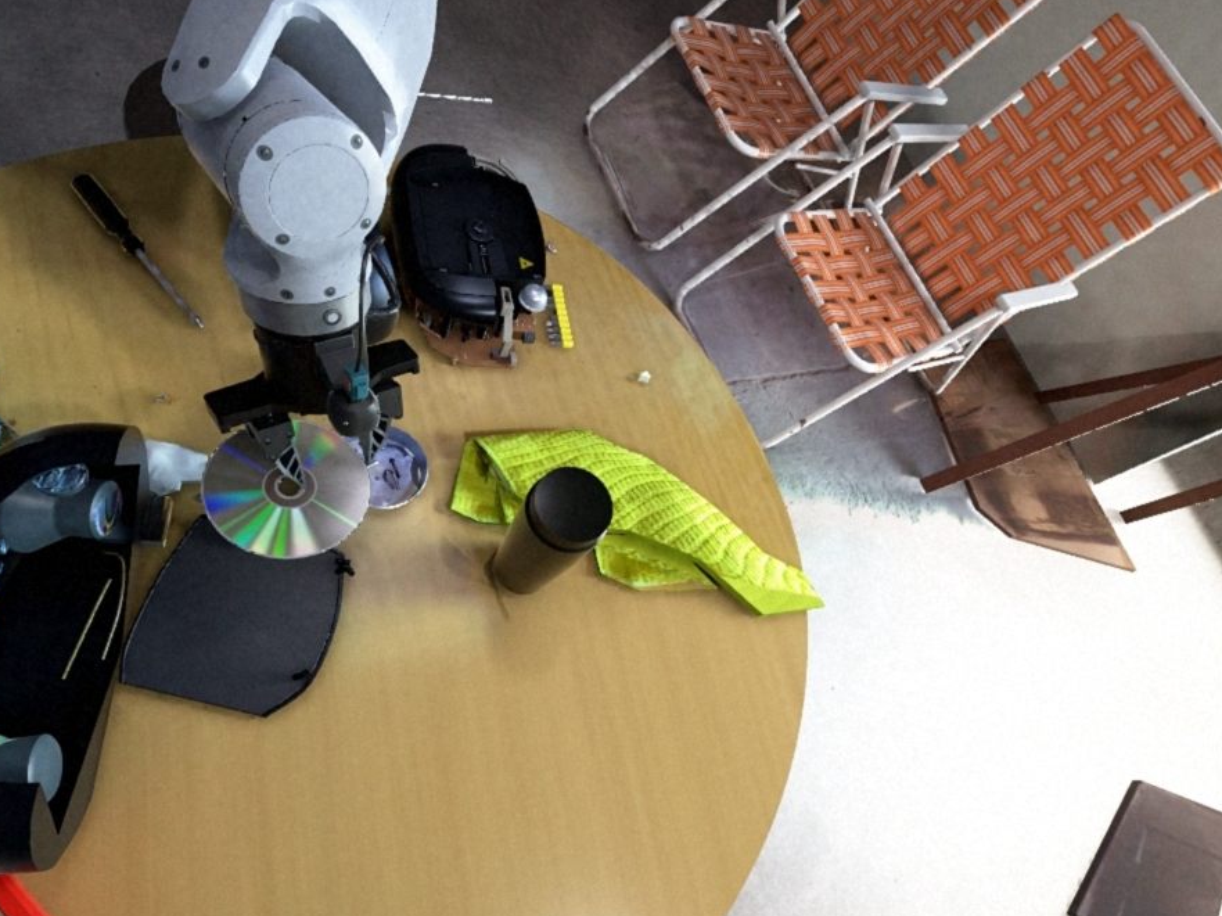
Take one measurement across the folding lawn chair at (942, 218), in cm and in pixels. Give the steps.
Real span ≈ 53.5 cm
Edges: (885, 138), (1011, 315)
Span in the image = sqrt((1011 - 885)^2 + (315 - 138)^2) = 217 px
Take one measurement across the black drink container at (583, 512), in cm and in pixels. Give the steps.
Real span ≈ 6.7 cm
Edges: (521, 503), (579, 560)
Span in the image = sqrt((579 - 521)^2 + (560 - 503)^2) = 81 px
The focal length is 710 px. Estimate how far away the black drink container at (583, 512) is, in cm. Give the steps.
Depth = focal length * real span / span in the image = 710 * 6.7 / 81 = 58.7 cm
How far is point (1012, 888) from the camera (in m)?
1.69
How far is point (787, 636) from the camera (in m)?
0.80
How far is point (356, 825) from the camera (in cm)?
56.6
